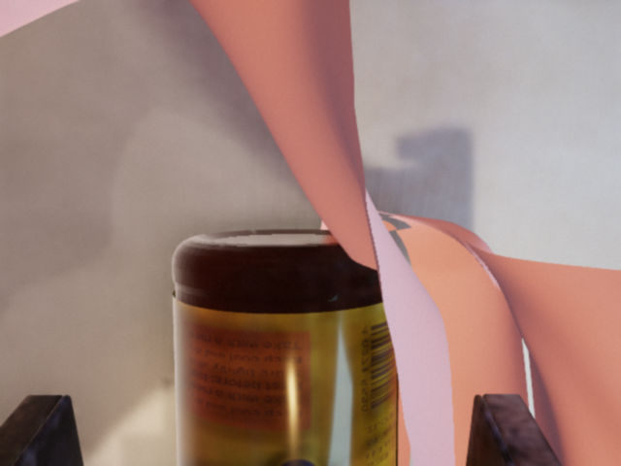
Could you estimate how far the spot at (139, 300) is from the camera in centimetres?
13.0 cm.
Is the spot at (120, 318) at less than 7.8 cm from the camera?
No.
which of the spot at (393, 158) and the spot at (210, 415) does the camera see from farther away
The spot at (393, 158).
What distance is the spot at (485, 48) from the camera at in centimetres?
14.5 cm.
